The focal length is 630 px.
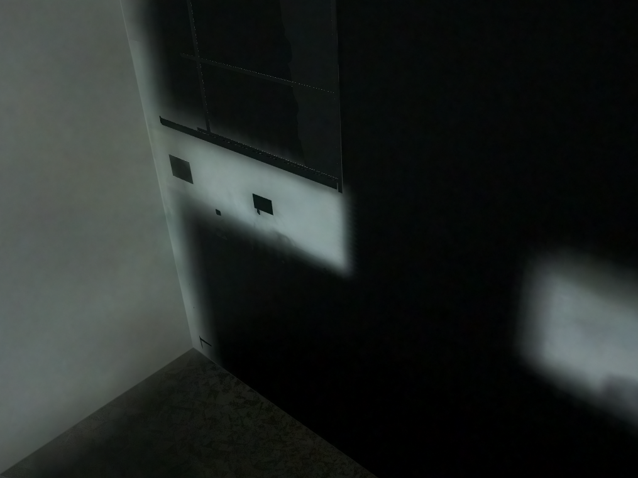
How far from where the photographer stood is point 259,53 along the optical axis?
2203 mm

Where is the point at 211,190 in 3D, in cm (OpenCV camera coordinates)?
(-47.9, -21.6, 281.4)

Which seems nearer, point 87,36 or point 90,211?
point 87,36

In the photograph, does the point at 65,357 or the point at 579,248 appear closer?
the point at 579,248

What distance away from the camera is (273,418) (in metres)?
3.21

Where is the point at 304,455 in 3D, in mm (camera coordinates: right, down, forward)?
(-69, 1034, 3009)

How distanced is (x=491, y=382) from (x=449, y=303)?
0.31 metres

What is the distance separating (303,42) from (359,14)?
26.2 cm

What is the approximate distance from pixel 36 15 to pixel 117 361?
174.6 cm

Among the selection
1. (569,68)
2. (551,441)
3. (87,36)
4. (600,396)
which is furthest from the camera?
(87,36)

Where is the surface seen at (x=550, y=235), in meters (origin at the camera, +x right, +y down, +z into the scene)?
(0.628, -0.010, 1.707)

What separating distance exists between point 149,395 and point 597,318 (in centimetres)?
244.7

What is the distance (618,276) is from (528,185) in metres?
0.33

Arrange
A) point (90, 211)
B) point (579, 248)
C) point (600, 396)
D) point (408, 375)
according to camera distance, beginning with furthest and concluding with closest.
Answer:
point (90, 211), point (408, 375), point (600, 396), point (579, 248)

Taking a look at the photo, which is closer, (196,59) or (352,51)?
(352,51)

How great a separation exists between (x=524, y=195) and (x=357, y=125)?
1.932 feet

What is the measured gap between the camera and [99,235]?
9.757ft

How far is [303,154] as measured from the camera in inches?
89.55

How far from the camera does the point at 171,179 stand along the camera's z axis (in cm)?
302.6

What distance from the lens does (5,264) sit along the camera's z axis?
2682 millimetres

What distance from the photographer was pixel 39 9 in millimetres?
2437

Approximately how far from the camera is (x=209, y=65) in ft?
7.97

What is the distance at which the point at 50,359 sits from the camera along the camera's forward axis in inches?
118.36
